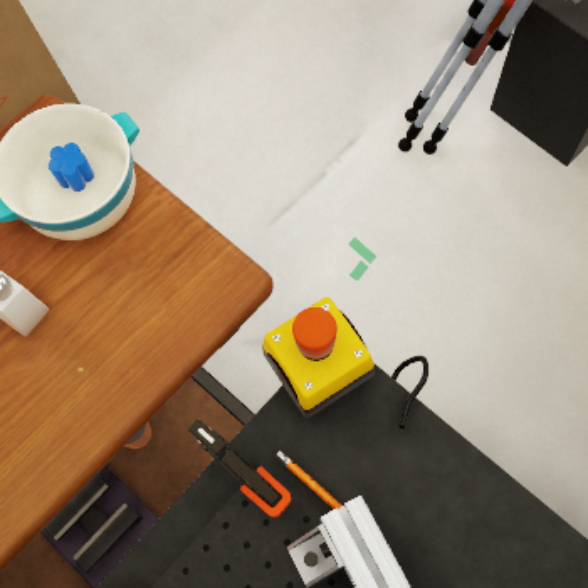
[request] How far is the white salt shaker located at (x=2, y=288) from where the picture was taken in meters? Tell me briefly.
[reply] Looks like 0.72 meters.
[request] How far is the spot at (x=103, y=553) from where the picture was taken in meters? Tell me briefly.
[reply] Looks like 1.29 meters.
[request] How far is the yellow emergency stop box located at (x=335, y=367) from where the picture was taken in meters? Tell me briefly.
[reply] Looks like 0.71 meters.
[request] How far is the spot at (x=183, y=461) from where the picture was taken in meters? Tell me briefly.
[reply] Looks like 1.39 meters.
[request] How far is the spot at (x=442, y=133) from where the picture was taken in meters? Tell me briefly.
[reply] Looks like 1.63 meters.
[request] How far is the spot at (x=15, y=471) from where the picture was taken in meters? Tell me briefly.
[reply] Looks like 0.73 meters.
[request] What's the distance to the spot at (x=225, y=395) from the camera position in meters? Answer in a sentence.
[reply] That's 1.44 meters.
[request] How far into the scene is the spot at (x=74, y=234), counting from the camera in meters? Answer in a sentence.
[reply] The spot at (x=74, y=234) sits about 0.79 meters away.
